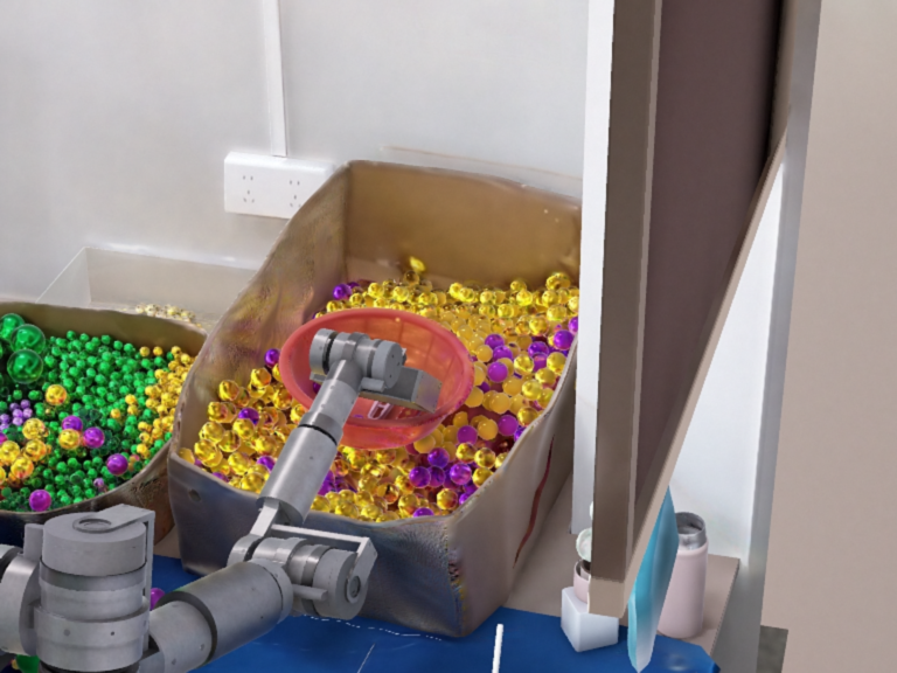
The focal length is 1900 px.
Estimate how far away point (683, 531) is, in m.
2.425
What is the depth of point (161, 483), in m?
2.569
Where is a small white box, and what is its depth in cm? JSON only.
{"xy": [584, 626], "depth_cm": 239.3}
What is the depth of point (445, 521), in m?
2.325
